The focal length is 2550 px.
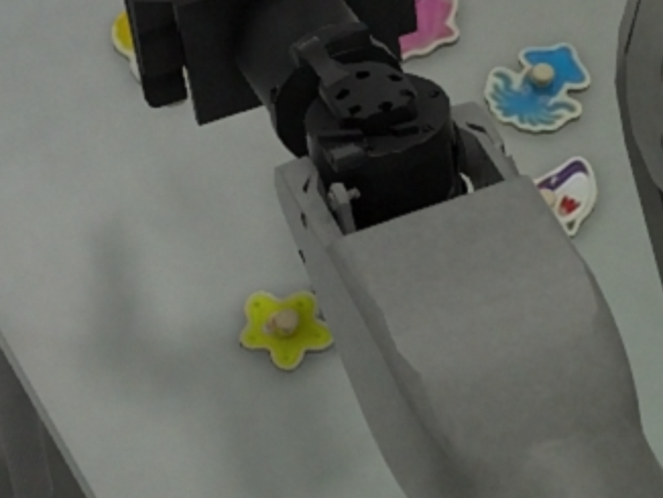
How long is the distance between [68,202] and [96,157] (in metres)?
0.032

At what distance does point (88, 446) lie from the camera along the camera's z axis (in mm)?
1268

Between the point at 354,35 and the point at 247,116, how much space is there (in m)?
0.281

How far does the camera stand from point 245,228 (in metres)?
1.337

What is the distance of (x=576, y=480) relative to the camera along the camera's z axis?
96.2 cm

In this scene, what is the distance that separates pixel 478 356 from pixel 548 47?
441 mm

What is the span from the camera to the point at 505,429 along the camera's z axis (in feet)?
3.195

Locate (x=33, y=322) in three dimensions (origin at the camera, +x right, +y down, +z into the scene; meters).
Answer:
(-0.153, 0.038, 1.307)

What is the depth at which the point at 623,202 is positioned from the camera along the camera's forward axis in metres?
1.345

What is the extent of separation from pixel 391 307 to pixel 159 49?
23.8 cm

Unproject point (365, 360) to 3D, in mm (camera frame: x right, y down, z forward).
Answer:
(13, 45, 1025)

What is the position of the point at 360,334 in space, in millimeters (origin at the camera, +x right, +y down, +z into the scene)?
(12, 34, 1017)

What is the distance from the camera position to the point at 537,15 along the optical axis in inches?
55.60

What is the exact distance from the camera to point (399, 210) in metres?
1.060

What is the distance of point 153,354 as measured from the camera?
1.296m

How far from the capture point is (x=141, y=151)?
1.364m

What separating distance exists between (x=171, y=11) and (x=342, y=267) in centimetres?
20.1

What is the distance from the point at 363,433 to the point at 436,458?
291 mm
